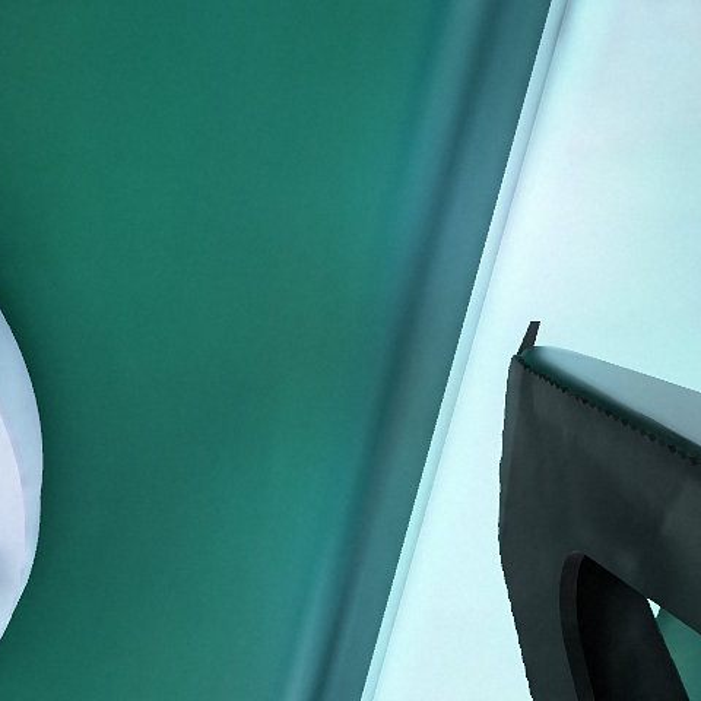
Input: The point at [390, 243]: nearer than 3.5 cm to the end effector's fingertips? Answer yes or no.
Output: No.
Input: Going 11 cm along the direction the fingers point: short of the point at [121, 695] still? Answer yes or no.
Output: No.
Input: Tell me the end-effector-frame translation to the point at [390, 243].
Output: 3.7 cm right / 1.2 cm down / 6.5 cm forward.
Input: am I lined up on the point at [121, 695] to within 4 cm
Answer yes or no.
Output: No.
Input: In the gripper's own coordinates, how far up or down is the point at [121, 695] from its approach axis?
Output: 9.1 cm down.
